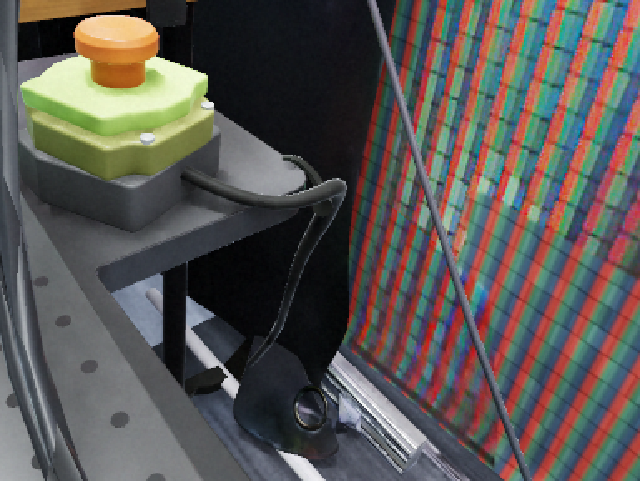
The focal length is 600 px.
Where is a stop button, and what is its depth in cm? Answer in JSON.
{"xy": [150, 114], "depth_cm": 28.6}
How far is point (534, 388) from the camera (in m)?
0.86
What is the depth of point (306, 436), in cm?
108.6
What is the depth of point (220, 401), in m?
1.20
